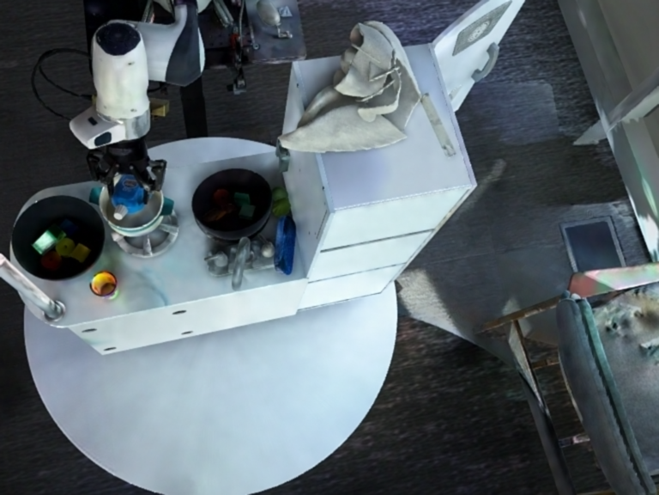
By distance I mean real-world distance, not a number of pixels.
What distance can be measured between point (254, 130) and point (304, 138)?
1665 mm

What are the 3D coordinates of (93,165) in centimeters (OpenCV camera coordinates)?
(-43.2, -15.0, 123.3)

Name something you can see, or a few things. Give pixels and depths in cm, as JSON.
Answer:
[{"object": "small multicoloured cup", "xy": [109, 290], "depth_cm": 136.2}, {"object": "white mouse", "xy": [269, 15], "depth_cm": 192.3}, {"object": "blue sponge", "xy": [283, 263], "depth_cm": 136.9}, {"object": "lounge chair", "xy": [616, 326], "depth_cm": 228.7}, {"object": "towel", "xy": [361, 95], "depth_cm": 109.7}]

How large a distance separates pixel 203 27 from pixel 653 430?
189.7 cm

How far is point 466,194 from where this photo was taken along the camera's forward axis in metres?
1.15

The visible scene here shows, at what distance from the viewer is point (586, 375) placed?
175.4cm

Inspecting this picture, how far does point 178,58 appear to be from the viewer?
1139 millimetres

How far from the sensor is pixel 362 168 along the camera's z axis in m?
1.10

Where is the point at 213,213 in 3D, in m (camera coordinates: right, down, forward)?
(-0.248, -0.072, 1.436)

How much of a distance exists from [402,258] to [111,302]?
62.6 centimetres

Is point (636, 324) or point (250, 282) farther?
point (636, 324)

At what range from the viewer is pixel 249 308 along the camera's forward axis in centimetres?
158.7

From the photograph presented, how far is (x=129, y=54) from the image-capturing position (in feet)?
3.44

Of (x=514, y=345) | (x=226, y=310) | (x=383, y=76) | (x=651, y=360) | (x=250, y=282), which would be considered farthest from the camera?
(x=514, y=345)

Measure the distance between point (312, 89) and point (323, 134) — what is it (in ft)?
0.32

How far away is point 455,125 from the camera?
1.15m

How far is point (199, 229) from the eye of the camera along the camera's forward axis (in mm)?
1427

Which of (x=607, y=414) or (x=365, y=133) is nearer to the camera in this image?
(x=365, y=133)
